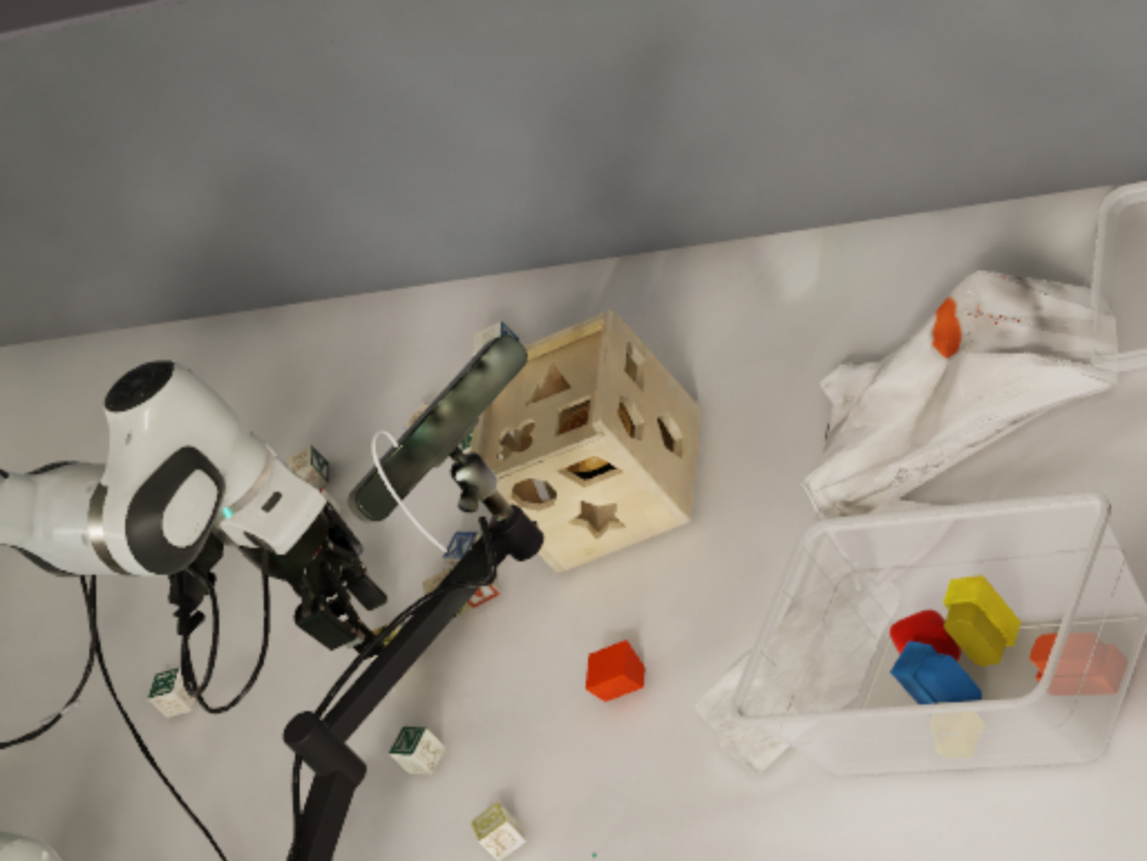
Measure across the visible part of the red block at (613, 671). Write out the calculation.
Actual span ≈ 5.1 cm
Edges: (585, 682), (641, 661)
Span in pixels = √((641 - 585)² + (682 - 661)²) = 60 px
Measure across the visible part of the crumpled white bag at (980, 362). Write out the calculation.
Actual span ≈ 25.4 cm
Edges: (825, 443), (1090, 306)
Span in pixels = √((1090 - 825)² + (443 - 306)²) = 298 px
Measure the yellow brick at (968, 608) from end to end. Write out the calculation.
Actual span ≈ 6.8 cm
Edges: (948, 583), (1003, 650)
Span in pixels = √((1003 - 948)² + (650 - 583)²) = 87 px
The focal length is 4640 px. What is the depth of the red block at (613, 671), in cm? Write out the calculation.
Distance from the camera = focal length × actual span / span in pixels = 4640 × 5.1 / 60 = 394.4 cm
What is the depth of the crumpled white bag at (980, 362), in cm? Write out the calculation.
Distance from the camera = focal length × actual span / span in pixels = 4640 × 25.4 / 298 = 395.5 cm
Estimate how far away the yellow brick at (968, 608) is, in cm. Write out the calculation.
Distance from the camera = focal length × actual span / span in pixels = 4640 × 6.8 / 87 = 362.7 cm
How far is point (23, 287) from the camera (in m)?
4.807
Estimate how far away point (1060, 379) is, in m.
3.816
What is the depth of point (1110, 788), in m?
3.524
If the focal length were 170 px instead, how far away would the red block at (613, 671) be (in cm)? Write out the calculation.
Distance from the camera = focal length × actual span / span in pixels = 170 × 5.1 / 60 = 14.4 cm
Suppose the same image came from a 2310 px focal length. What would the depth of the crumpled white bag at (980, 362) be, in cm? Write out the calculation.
Distance from the camera = focal length × actual span / span in pixels = 2310 × 25.4 / 298 = 196.9 cm
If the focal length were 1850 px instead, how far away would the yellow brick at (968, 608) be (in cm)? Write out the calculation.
Distance from the camera = focal length × actual span / span in pixels = 1850 × 6.8 / 87 = 144.6 cm
